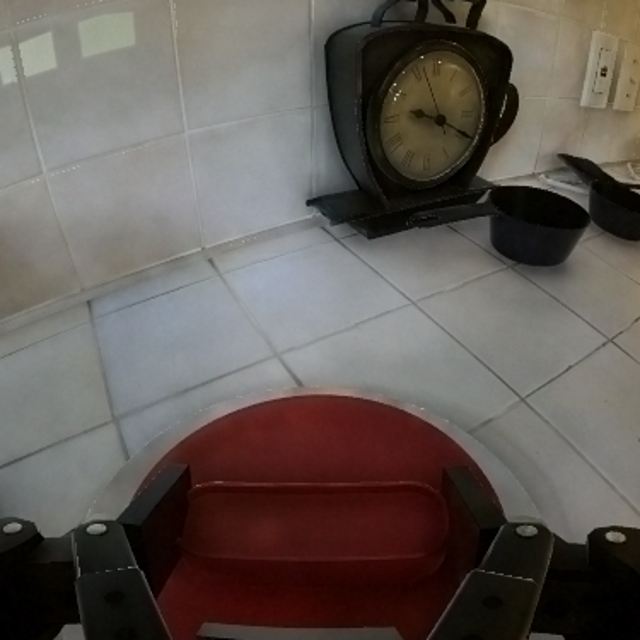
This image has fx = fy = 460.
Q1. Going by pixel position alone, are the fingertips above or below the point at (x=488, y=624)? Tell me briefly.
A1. In the image, the fingertips are above the point at (x=488, y=624).

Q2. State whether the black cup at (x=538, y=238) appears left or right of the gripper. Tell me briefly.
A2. Easy: right.

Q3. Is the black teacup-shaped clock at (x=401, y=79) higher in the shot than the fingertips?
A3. Yes.

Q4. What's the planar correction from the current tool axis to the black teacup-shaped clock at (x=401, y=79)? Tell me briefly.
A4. About 0.058 meters to the right and 0.229 meters up.

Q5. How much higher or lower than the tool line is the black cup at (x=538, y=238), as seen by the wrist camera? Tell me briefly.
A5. I'd say 0.106 meters up.

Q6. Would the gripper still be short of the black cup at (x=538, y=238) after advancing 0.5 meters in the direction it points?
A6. No.

